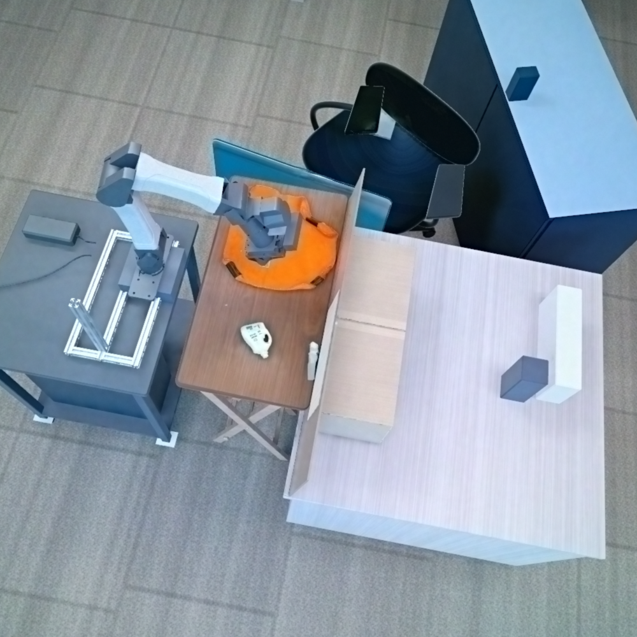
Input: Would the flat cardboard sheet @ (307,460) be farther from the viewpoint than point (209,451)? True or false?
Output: False.
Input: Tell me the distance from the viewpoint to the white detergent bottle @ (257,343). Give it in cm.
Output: 158 centimeters.
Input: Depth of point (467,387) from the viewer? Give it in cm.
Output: 173 centimeters.
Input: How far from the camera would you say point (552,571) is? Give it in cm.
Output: 217 centimeters.
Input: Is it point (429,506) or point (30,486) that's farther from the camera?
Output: Point (30,486).
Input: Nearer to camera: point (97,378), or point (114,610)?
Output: Point (97,378).
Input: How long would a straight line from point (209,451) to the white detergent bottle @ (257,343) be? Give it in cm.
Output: 82 centimeters.
